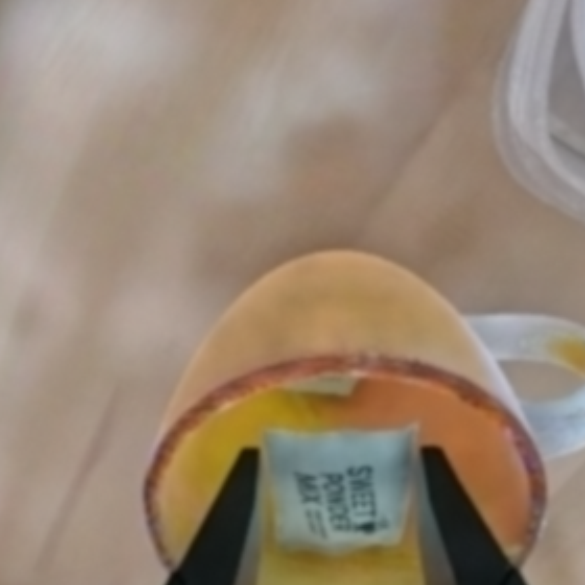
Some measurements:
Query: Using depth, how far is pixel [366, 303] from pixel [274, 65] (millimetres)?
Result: 97 millimetres
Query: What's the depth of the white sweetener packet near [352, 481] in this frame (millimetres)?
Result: 121 millimetres
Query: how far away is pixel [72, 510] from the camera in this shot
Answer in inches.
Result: 10.0 inches
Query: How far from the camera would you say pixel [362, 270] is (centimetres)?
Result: 14.2 centimetres
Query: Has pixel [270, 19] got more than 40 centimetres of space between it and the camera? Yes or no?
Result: No
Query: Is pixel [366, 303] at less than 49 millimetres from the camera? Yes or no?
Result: No
